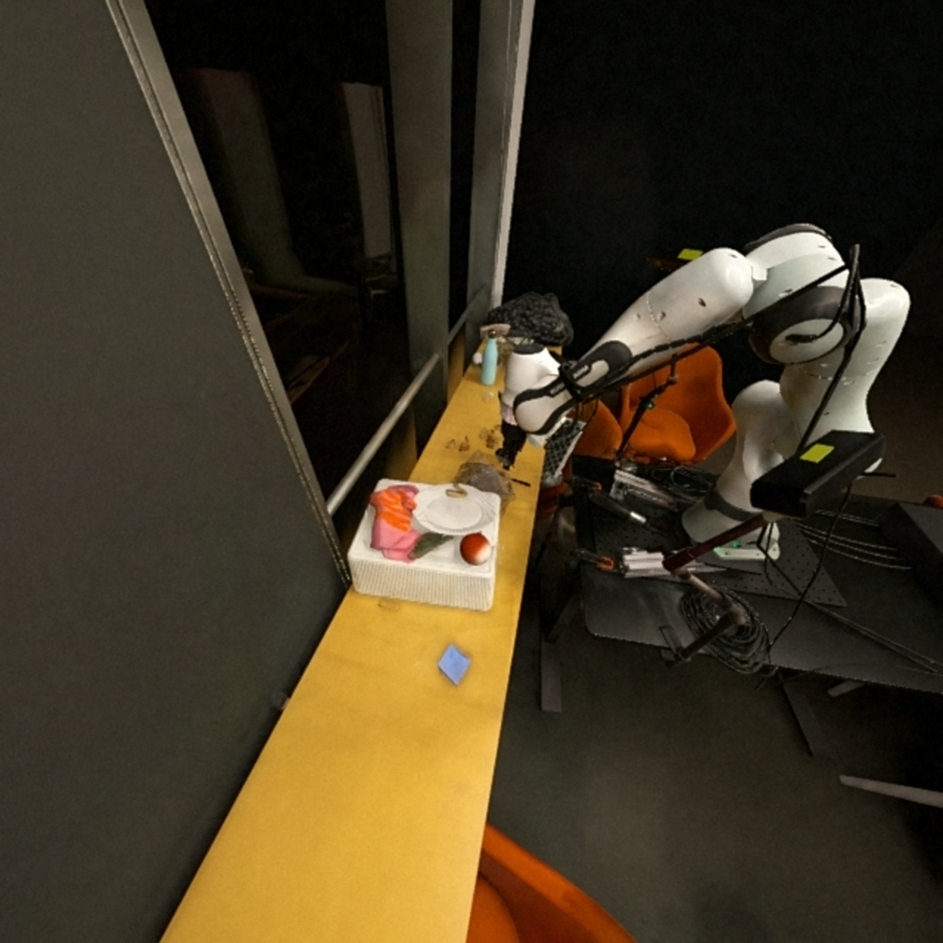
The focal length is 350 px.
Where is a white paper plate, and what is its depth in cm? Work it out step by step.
Pixel: (467, 516)
Opposite edges: (415, 509), (496, 509)
Span in the image = 496 - 415 = 81 px
Actual span ≈ 21.4 cm
Depth = focal length * actual span / span in the image = 350 * 21.4 / 81 = 92.5 cm
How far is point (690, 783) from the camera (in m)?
1.280
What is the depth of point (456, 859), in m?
0.621
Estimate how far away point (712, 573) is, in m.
0.892
